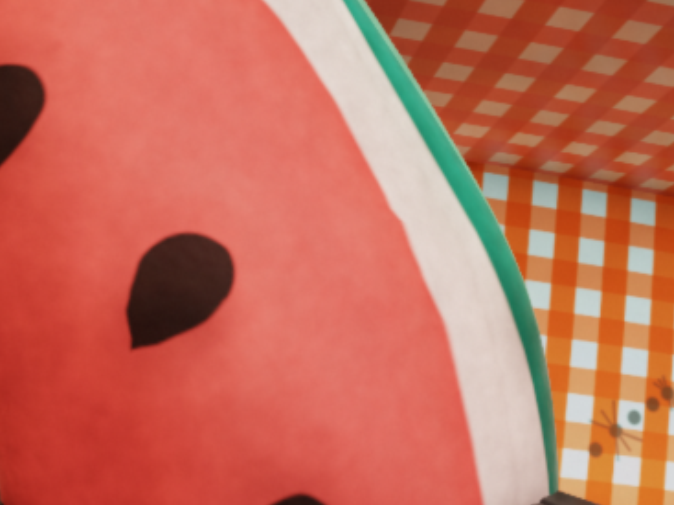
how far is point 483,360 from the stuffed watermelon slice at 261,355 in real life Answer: approximately 0.8 inches
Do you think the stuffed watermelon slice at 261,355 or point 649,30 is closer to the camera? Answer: the stuffed watermelon slice at 261,355
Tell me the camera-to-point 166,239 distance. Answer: approximately 3.2 inches
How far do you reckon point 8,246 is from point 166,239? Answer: approximately 0.5 inches
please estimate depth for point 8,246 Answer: approximately 3.1 inches
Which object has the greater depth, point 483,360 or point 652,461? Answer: point 652,461
